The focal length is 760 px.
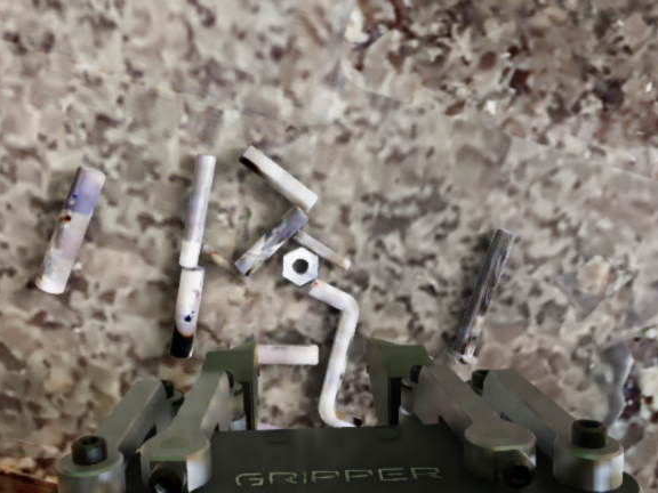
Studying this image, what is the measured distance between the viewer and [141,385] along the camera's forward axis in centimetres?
14.8

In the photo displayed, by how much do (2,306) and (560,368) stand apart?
0.204 meters

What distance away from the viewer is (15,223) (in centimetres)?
26.4

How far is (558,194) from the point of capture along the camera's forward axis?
276 millimetres

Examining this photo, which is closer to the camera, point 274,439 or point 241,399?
point 274,439

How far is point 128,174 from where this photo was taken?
0.866 feet

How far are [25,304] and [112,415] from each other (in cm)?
15.4

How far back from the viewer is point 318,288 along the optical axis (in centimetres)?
26.9

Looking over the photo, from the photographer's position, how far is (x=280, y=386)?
28.1 cm

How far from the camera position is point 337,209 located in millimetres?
271

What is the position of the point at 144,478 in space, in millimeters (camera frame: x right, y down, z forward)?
(-29, 37, 119)

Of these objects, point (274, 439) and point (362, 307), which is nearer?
point (274, 439)

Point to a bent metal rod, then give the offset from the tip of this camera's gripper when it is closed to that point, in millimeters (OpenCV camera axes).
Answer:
(335,368), offset (8, 14, 40)

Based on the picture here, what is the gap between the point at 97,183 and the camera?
0.255 m

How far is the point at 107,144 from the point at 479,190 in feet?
0.430

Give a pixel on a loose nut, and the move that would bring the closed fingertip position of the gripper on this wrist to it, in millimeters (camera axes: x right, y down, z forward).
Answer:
[312, 259], offset (0, -25, 34)

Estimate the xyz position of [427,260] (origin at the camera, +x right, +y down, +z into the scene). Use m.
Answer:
(0.035, 0.005, 0.277)

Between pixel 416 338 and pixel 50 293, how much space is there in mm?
133
